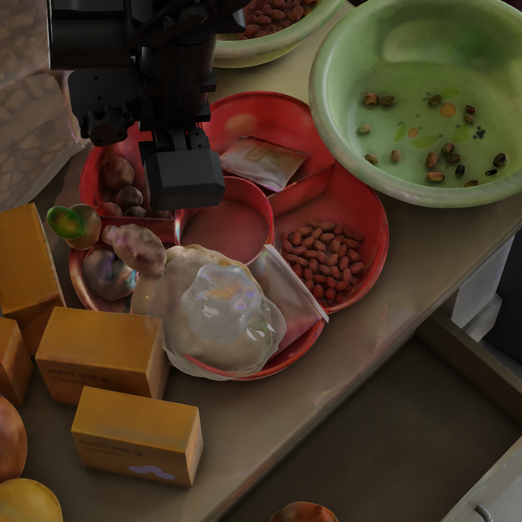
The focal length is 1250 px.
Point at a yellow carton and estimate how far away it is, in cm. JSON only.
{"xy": [117, 442], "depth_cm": 96.7}
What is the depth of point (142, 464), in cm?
100.9
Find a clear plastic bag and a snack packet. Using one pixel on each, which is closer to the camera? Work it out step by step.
Clear plastic bag: at (240, 337), depth ≈ 100.4 cm
Snack packet: at (272, 162), depth ≈ 114.8 cm
Comparison: 100.4 < 114.8
Closer: clear plastic bag
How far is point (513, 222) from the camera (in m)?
1.155
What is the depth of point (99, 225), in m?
1.077
